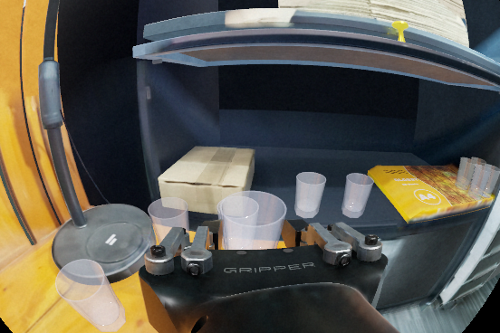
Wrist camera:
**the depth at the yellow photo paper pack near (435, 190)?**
Approx. 29.2 centimeters.

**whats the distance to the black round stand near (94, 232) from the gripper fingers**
Approx. 22.8 centimeters.

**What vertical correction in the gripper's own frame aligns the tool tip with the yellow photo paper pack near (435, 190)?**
2.5 centimeters down.

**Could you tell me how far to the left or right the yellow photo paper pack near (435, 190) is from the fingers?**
42.7 centimeters right.

